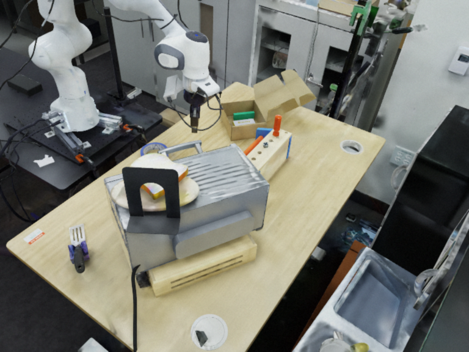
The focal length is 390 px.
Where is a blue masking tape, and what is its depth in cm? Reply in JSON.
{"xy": [160, 146], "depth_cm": 147.9}
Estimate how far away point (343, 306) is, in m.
1.096
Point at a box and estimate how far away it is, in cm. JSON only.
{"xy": [273, 95], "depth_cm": 163.1}
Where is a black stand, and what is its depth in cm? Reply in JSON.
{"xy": [170, 179], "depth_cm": 83.6}
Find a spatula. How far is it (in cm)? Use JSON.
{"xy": [76, 249], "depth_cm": 108.8}
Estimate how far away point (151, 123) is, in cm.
177.2
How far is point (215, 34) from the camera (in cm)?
250.2
